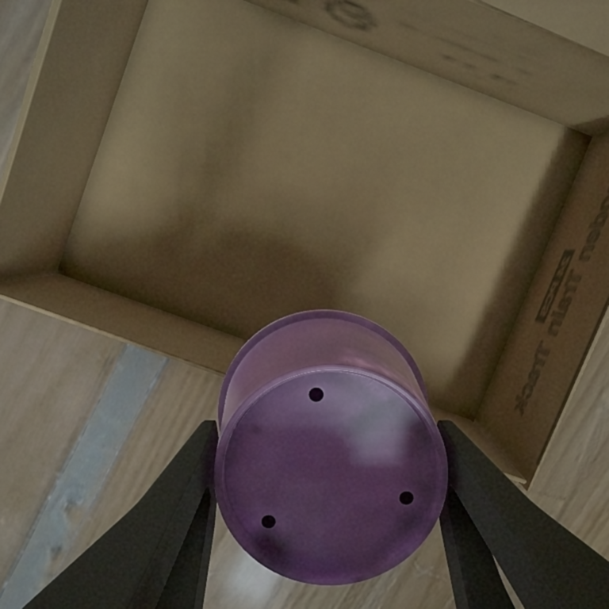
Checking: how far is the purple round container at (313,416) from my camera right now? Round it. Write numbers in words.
Four inches
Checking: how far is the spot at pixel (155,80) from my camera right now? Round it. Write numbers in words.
Eight inches
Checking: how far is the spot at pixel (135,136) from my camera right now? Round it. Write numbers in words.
Eight inches
